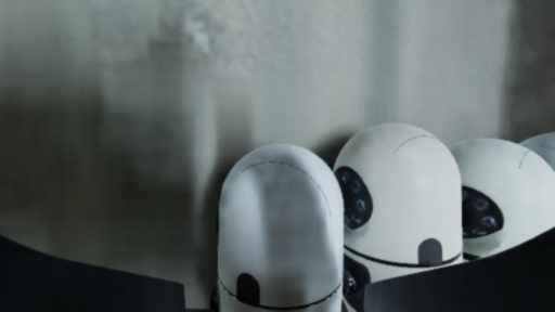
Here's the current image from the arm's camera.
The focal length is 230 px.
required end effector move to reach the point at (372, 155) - right: 4.9 centimeters, up: 5.4 centimeters, forward: 3.0 centimeters
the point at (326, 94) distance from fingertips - 12.7 centimeters
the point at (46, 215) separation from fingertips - 15.1 centimeters
